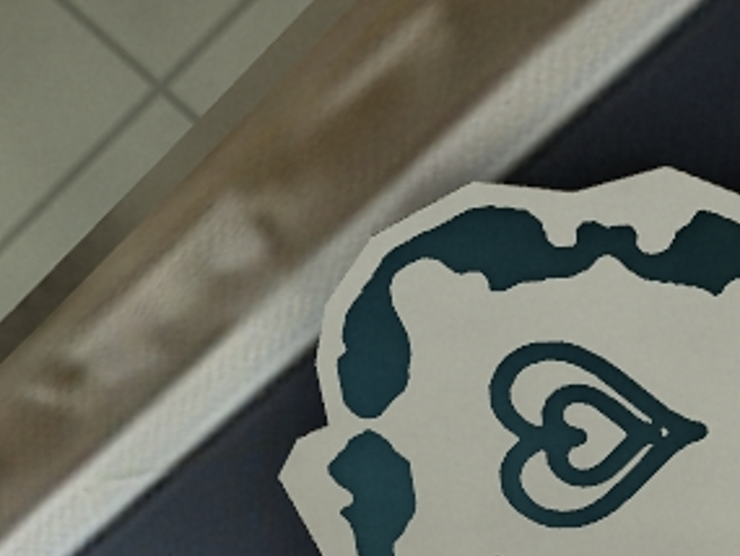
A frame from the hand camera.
Input: Estimate the true distance between the emblem tag located at (x=658, y=362) and pixel (x=61, y=422).
Output: 5.8 centimeters
Input: Which one is more distant from the lens: pixel (x=198, y=105) or pixel (x=61, y=422)?
Output: pixel (x=198, y=105)
Input: distance from camera to the emblem tag located at (x=658, y=362)?
Output: 16.9 centimeters
Input: How far does the camera sit from pixel (x=572, y=476)?
Output: 17.5 centimeters
Input: Does pixel (x=619, y=510) sit beyond the 40 centimeters mark from the camera? Reply YES or NO.
Output: NO
